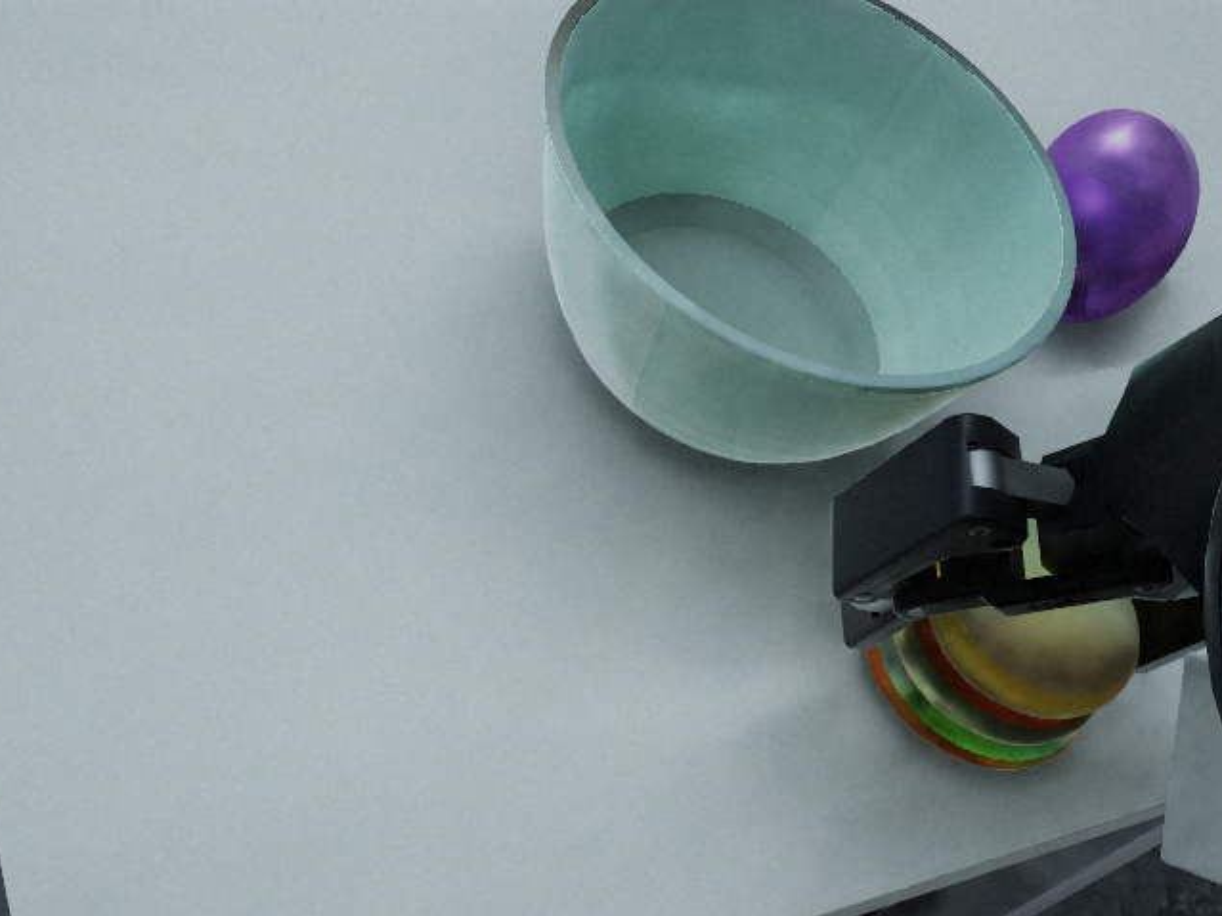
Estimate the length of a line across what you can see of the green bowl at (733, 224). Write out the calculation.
Physical size ~ 15.8 cm
Edge pixels: (545, 231), (1074, 231)
Size in pixels = 1074 - 545 = 529 px
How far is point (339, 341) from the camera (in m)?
0.439
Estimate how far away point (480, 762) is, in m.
0.385
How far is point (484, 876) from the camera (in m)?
0.369
